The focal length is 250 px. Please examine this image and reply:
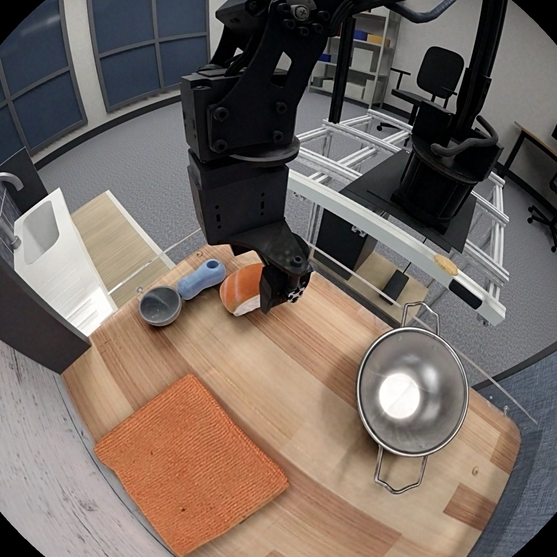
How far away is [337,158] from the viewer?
1.606 metres

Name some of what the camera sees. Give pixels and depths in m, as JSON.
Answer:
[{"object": "scoop", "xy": [158, 305], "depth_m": 0.200}, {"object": "orange cloth", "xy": [188, 434], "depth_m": 0.136}, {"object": "silver bowl", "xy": [396, 370], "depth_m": 0.177}, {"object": "kitchen cabinet", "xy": [113, 198], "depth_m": 0.486}]

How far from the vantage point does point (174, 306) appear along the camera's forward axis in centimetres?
20.0

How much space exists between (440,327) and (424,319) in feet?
0.276

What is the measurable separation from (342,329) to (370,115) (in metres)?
0.725

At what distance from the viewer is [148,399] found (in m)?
0.156

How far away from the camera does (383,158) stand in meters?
1.694

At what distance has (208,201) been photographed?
10.6 cm

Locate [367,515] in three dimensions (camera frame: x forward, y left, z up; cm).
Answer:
(11.2, -6.2, -16.6)

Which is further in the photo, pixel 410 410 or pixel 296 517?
pixel 410 410

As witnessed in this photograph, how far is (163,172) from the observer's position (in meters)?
1.424

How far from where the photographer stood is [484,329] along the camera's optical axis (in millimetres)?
852

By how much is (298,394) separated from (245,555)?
0.435 feet

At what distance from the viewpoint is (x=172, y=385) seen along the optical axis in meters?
0.154

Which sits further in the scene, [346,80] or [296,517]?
[346,80]

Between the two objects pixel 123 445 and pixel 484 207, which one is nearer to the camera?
pixel 123 445

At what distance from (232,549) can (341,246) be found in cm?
77.8

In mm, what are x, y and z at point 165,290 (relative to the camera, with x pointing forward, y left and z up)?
(199, 96, -10)
